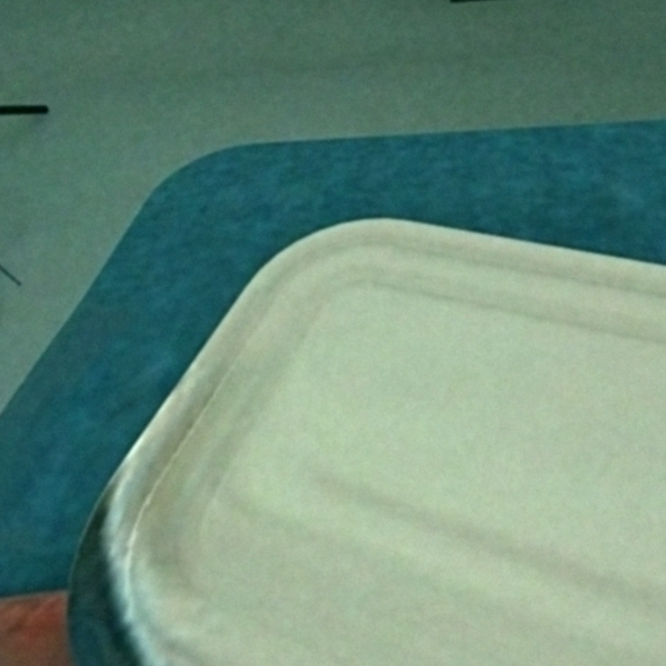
Determine the additional camera distance of pixel (x=390, y=388) over pixel (x=492, y=596). Use centimeters.
by 3.3 cm
Find the distance between pixel (x=641, y=242) and the camera. Use centimeters.
Maybe 20.0 cm.
Relative to pixel (x=341, y=606), how far back does pixel (x=486, y=250) sit? Use centimeters.
4.6 cm farther.
Which sits further from the lens, pixel (x=98, y=344) or pixel (x=610, y=616)?
Pixel (x=98, y=344) is further.
